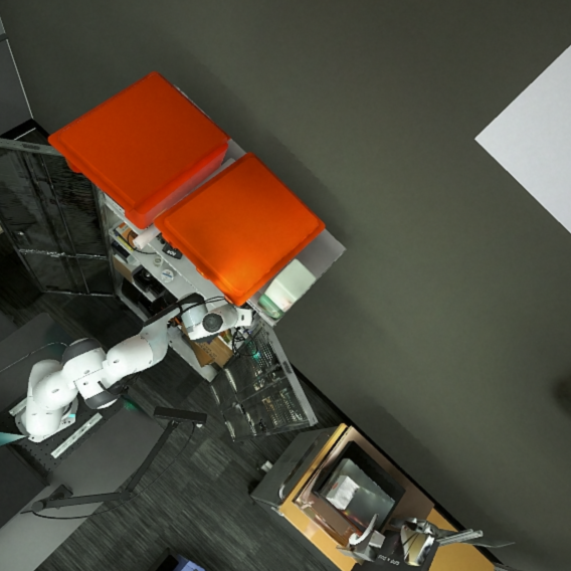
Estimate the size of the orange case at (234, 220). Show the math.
Physical size ≈ 38.1 cm
Edges: (202, 185), (280, 270)
Size in pixels = sqrt((280 - 202)^2 + (270 - 185)^2) = 115 px
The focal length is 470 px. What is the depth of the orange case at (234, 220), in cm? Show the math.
Distance from the camera = focal length * physical size / size in pixels = 470 * 38.1 / 115 = 155.7 cm
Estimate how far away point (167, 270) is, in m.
2.299
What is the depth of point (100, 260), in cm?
251.4
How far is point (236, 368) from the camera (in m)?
2.281
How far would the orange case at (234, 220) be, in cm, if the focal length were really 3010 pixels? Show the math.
Distance from the camera = focal length * physical size / size in pixels = 3010 * 38.1 / 115 = 997.2 cm
